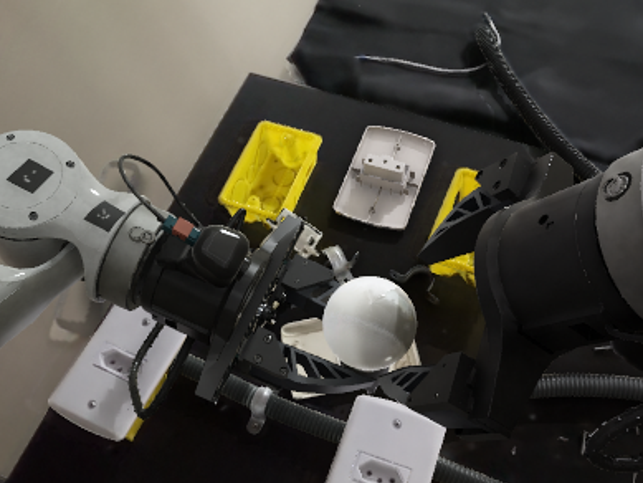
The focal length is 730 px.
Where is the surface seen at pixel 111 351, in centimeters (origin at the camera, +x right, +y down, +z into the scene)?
(-18.2, 9.5, 63.8)

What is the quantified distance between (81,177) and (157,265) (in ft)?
0.258

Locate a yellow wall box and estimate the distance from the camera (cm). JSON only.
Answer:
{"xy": [275, 174], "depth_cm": 78.0}

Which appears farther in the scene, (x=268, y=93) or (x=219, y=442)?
(x=268, y=93)

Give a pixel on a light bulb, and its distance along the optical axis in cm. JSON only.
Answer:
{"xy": [371, 339], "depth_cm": 43.6}

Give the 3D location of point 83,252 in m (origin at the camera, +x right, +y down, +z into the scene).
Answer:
(-0.157, 0.007, 0.487)

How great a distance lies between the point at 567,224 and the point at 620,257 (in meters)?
0.032

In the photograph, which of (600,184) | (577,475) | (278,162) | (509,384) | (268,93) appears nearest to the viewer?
(600,184)

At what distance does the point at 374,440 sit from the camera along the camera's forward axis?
1.888 feet

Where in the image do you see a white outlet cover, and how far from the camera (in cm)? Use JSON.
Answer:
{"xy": [394, 191], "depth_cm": 75.4}

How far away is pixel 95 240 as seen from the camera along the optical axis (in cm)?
48.6

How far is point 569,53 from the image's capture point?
87.2 centimetres

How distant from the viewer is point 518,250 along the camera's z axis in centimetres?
31.4

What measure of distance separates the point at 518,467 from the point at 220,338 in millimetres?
288

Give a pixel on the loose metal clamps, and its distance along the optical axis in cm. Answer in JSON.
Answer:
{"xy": [338, 265], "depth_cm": 70.2}

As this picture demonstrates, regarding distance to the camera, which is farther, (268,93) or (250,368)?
(268,93)

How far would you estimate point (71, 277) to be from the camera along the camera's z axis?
20.07 inches

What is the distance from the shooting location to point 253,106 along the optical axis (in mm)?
833

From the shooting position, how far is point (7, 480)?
2.069ft

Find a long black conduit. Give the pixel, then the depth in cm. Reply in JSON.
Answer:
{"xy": [509, 90], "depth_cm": 80.8}

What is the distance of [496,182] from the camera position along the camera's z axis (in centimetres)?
38.9

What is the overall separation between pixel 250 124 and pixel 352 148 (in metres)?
0.119
